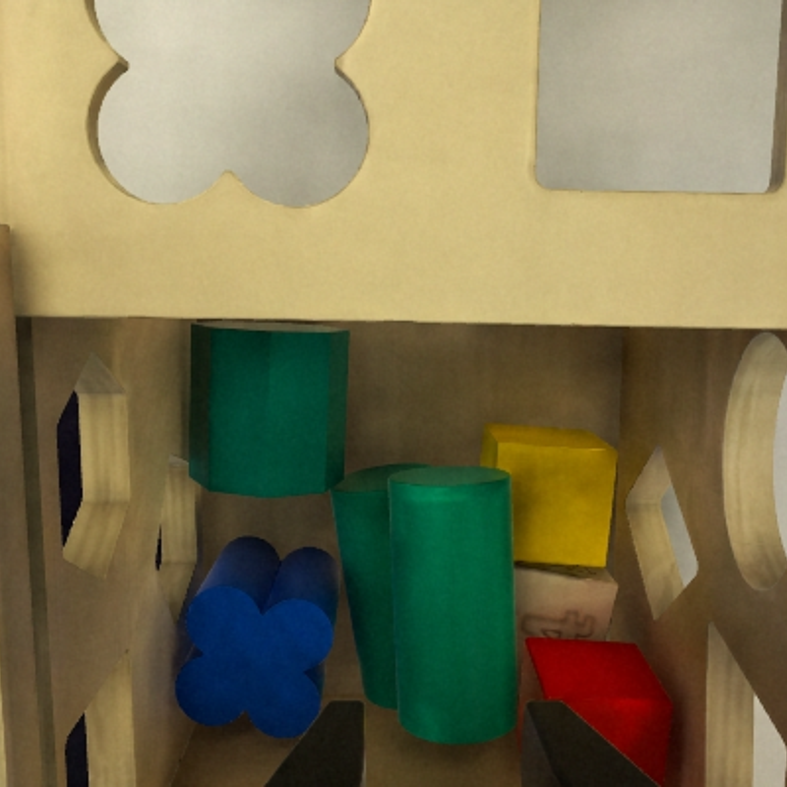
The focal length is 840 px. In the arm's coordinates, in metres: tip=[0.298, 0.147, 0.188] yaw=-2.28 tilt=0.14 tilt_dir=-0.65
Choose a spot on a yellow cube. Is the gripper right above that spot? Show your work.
Yellow cube: pixel (561, 522)
Where the gripper would land: (412, 508)
Offset right in the picture ≈ 0.038 m
Offset up in the picture ≈ -0.009 m
Picture right, in the arm's axes = (cos(yaw), sin(yaw)) = (cos(-2.28), sin(-2.28)) = (-0.651, -0.759)
Picture up, in the arm's axes = (-sin(yaw), cos(yaw)) = (0.759, -0.651)
Move = offset right × picture right + offset up × picture up = 0.038 × (-0.651, -0.759) + (-0.009) × (0.759, -0.651) = (-0.032, -0.023) m
New position = tip + move = (0.298, 0.147) + (-0.032, -0.023) = (0.266, 0.124) m
Distance to move = √((-0.032)² + (-0.023)²) = 0.039 m
Lined up (within 0.02 m)? 0.039 ≥ 0.02, so no
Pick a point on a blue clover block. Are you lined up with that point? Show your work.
Blue clover block: pixel (246, 634)
Where the gripper would land: (412, 508)
Offset right in the picture ≈ -0.040 m
Offset up in the picture ≈ -0.035 m
Picture right, in the arm's axes = (cos(yaw), sin(yaw)) = (cos(-2.28), sin(-2.28)) = (-0.651, -0.759)
Picture up, in the arm's axes = (-sin(yaw), cos(yaw)) = (0.759, -0.651)
Move = offset right × picture right + offset up × picture up = -0.040 × (-0.651, -0.759) + (-0.035) × (0.759, -0.651) = (-0.001, 0.053) m
New position = tip + move = (0.298, 0.147) + (-0.001, 0.053) = (0.297, 0.200) m
Distance to move = √((-0.001)² + 0.053²) = 0.053 m
Lined up (within 0.02 m)? 0.053 ≥ 0.02, so no
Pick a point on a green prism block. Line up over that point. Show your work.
Green prism block: pixel (276, 445)
Where the gripper would land: (412, 508)
Offset right in the picture ≈ -0.032 m
Offset up in the picture ≈ 0.012 m
Picture right, in the arm's axes = (cos(yaw), sin(yaw)) = (cos(-2.28), sin(-2.28)) = (-0.651, -0.759)
Picture up, in the arm's axes = (-sin(yaw), cos(yaw)) = (0.759, -0.651)
Move = offset right × picture right + offset up × picture up = -0.032 × (-0.651, -0.759) + 0.012 × (0.759, -0.651) = (0.030, 0.016) m
New position = tip + move = (0.298, 0.147) + (0.030, 0.016) = (0.328, 0.163) m
Distance to move = √(0.030² + 0.016²) = 0.034 m
Lined up before the move (within 0.02 m)? 0.034 ≥ 0.02, so no
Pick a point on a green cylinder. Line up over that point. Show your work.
Green cylinder: pixel (455, 697)
Where the gripper would land: (412, 508)
Offset right in the picture ≈ 0.010 m
Offset up in the picture ≈ -0.042 m
Picture right, in the arm's axes = (cos(yaw), sin(yaw)) = (cos(-2.28), sin(-2.28)) = (-0.651, -0.759)
Picture up, in the arm's axes = (-sin(yaw), cos(yaw)) = (0.759, -0.651)
Move = offset right × picture right + offset up × picture up = 0.010 × (-0.651, -0.759) + (-0.042) × (0.759, -0.651) = (-0.038, 0.020) m
New position = tip + move = (0.298, 0.147) + (-0.038, 0.020) = (0.260, 0.167) m
Distance to move = √((-0.038)² + 0.020²) = 0.043 m
Lined up before the move (within 0.02 m)? 0.043 ≥ 0.02, so no
